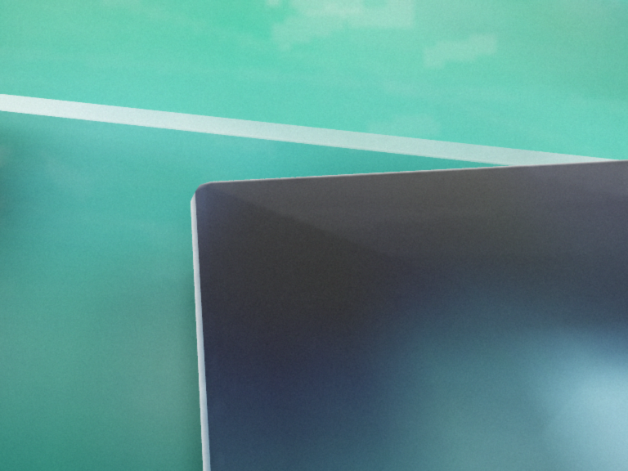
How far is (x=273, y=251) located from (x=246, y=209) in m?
0.016

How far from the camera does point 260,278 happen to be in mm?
158

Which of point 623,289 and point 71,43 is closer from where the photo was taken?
point 623,289

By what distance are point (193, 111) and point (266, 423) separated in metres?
0.163

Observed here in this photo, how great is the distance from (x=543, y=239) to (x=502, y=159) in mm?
86

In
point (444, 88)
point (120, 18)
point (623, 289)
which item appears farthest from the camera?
point (120, 18)

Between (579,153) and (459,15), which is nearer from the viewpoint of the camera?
(579,153)

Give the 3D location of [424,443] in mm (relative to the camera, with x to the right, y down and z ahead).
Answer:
(19, 35, 127)

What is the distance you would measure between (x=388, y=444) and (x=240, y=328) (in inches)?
1.46

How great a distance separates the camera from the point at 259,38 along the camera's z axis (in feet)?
1.045

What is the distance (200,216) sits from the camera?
0.572 ft

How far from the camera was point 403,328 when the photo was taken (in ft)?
0.485

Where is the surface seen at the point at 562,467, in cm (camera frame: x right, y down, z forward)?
(4.1, 3.8, 12.5)

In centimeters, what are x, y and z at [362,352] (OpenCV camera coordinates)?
(0.9, 2.2, 14.3)

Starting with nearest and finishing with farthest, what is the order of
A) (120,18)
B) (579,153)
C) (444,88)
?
1. (579,153)
2. (444,88)
3. (120,18)

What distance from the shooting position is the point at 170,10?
1.103 ft

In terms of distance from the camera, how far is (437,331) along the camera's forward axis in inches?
5.81

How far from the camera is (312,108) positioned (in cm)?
27.5

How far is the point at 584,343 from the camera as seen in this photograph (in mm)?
147

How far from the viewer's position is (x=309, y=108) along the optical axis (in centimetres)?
27.5

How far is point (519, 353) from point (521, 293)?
0.057 feet
